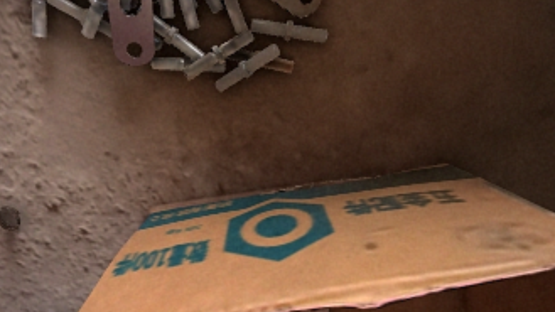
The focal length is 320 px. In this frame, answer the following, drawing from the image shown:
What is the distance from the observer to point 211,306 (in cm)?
13.8

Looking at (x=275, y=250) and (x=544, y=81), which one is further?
(x=544, y=81)

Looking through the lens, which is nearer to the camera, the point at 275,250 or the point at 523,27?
the point at 275,250

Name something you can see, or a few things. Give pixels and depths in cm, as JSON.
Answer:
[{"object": "stud", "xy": [270, 29], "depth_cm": 21.2}]

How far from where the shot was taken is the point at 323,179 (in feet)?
0.852

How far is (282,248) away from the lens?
0.170 meters

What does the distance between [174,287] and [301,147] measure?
13.8 centimetres

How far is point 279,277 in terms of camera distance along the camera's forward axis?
0.148 m

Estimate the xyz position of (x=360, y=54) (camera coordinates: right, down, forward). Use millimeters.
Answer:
(52, -70, 231)

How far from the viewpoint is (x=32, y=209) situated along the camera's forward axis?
0.816 feet

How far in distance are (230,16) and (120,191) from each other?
6.43 inches

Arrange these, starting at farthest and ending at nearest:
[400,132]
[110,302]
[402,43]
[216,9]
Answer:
1. [400,132]
2. [402,43]
3. [216,9]
4. [110,302]

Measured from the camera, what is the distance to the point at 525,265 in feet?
0.442

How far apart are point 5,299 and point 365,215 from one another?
348 millimetres

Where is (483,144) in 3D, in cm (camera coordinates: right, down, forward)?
(14.8, -0.8, 26.0)

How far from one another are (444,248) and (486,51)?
15.6 centimetres

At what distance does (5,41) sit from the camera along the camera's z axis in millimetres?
206

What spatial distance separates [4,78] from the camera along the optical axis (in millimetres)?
214
